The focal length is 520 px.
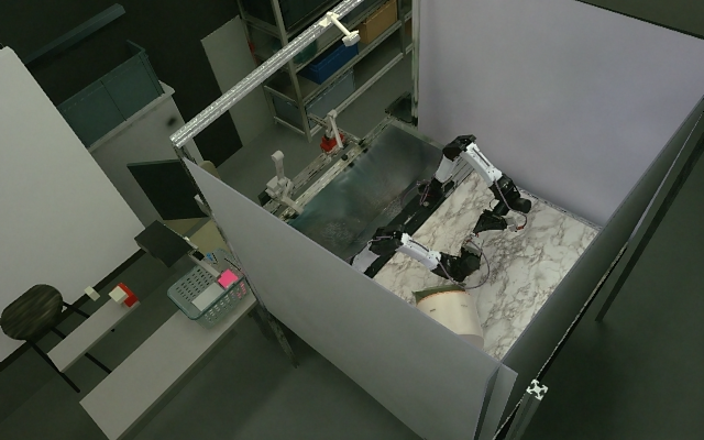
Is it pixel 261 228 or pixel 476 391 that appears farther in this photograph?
pixel 261 228

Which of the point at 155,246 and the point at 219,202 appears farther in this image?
the point at 155,246

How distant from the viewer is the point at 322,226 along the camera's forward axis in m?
2.48

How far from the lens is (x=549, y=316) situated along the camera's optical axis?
1.29 m

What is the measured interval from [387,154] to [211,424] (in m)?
1.70

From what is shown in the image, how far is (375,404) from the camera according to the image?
2725 mm

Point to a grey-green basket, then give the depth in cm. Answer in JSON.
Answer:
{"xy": [187, 306], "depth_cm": 228.2}

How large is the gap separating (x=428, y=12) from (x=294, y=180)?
3.340 feet

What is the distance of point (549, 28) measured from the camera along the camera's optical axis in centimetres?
189.2

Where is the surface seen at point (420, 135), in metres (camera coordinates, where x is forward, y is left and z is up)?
(2.760, -0.363, 0.445)

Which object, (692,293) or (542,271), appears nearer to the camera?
(542,271)

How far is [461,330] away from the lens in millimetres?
1825

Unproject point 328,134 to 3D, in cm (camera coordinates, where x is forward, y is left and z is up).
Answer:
(261.5, 11.8, 42.7)

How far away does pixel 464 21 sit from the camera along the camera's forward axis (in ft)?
6.99

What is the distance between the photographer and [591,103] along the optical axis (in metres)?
1.97

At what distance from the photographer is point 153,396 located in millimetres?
2076

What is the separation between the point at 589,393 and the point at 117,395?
2211 millimetres

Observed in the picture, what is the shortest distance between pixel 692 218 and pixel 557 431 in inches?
63.48
